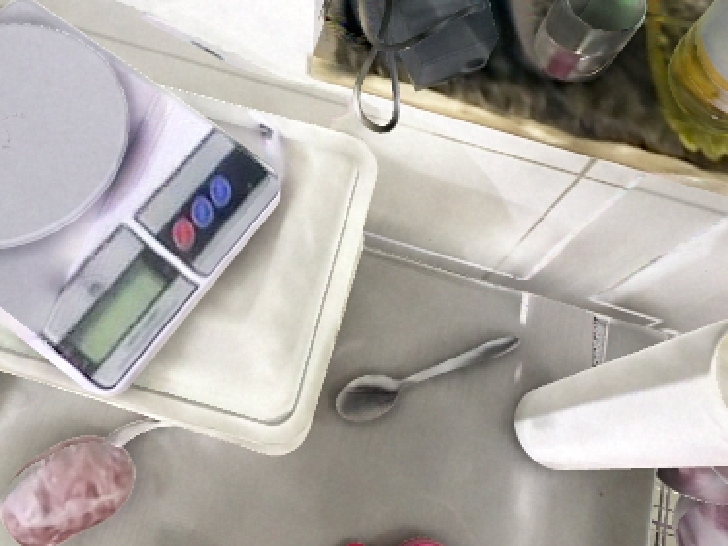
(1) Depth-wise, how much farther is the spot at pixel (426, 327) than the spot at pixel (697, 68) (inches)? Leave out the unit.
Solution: 9.0
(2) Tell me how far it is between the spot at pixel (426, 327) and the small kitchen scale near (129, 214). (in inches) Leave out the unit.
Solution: 13.6
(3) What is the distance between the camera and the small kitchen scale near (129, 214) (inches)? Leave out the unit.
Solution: 13.9
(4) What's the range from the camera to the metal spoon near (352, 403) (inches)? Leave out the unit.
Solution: 23.8
